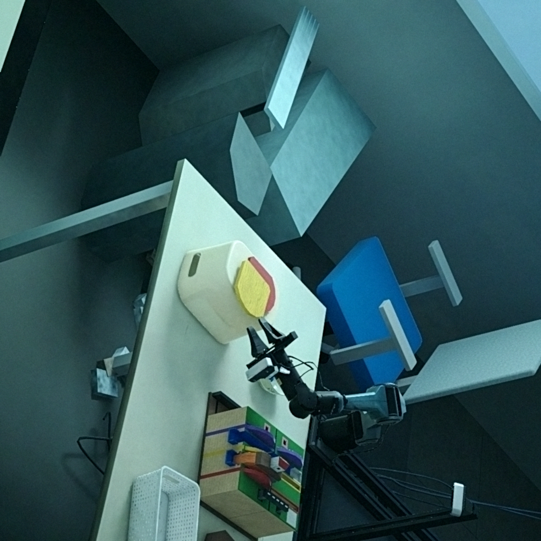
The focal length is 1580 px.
(1) Does pixel x=281, y=361 lie beyond 7 meters of the camera?
A) Yes
B) No
Solution: B
(2) What distance separates the white basket at x=145, y=510 from the camera?
A) 7.9 meters
B) 3.6 meters
Solution: B
(3) Please determine how far apart pixel x=383, y=142 and the yellow slab at x=258, y=289 are.
A) 1.8 meters
B) 3.3 meters
C) 6.0 meters
Solution: A
(4) How far is the straight bridge at x=276, y=501 away from the brown block at x=265, y=459?
A) 0.2 meters
B) 0.1 meters
C) 0.3 meters
Solution: B
(5) the camera and the purple slab at x=256, y=430 more than 7 meters apart?
A) No
B) Yes
Solution: A
(6) Calculate the distance from the purple slab at x=256, y=430 to the white basket at x=145, y=510.
A) 0.4 meters
B) 1.6 meters
C) 0.8 meters
D) 3.3 meters
Solution: A
(7) Out of pixel x=133, y=189 and the straight bridge at x=276, y=501, which is closer in?
A) the straight bridge at x=276, y=501
B) pixel x=133, y=189
Solution: A
(8) What's the length of the vector from pixel x=268, y=431 to pixel x=501, y=329?
A) 0.9 meters
B) 1.9 meters
Solution: B
